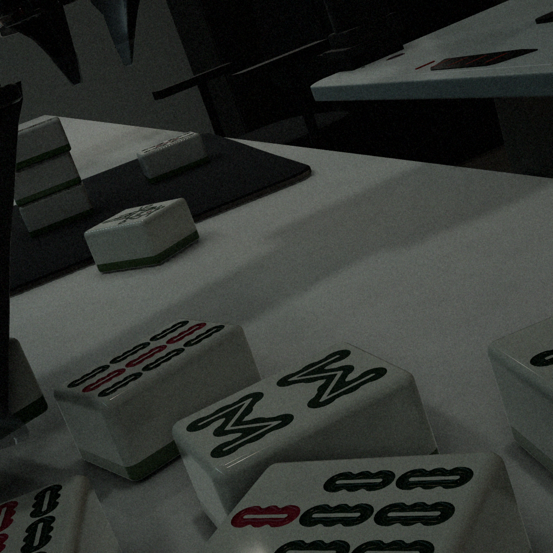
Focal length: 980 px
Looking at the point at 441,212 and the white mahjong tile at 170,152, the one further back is the white mahjong tile at 170,152.
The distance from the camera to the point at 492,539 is 14.0 cm.
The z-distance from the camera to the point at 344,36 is 99.5 cm.
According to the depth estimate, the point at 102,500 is 23.5 cm from the camera.
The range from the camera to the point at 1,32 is 98.1 cm.
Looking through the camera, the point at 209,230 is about 48.8 cm away.
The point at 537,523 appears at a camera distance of 16.7 cm.
